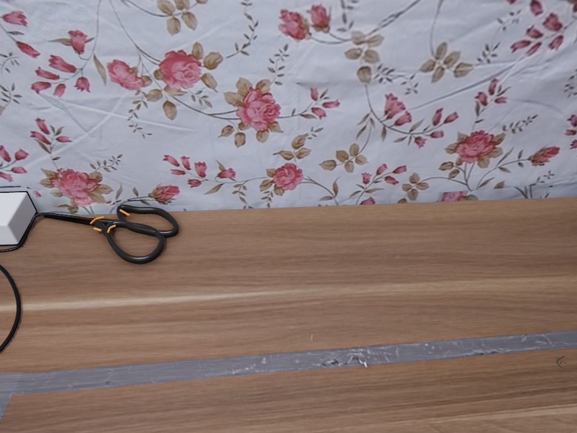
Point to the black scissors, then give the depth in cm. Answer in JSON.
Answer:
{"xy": [160, 235], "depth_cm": 60.6}

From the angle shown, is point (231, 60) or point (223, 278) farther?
point (223, 278)

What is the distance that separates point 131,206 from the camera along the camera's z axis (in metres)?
0.65

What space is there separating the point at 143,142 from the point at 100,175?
0.09 m

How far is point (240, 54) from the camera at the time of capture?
52.0cm

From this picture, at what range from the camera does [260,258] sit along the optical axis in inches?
23.30

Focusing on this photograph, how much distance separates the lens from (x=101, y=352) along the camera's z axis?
481 millimetres

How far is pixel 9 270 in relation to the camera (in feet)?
1.86

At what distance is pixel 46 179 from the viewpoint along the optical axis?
617 millimetres

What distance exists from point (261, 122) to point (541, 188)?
19.49 inches

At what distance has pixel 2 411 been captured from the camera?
43.0 cm

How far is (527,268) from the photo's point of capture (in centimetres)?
58.6

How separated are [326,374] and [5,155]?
0.51 metres

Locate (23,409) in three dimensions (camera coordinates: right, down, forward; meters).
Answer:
(-0.267, 0.195, 0.433)

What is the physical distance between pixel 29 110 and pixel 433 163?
22.33 inches

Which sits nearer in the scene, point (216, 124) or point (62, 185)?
point (216, 124)

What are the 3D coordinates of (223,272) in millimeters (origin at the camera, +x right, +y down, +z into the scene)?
(-86, 75, 572)
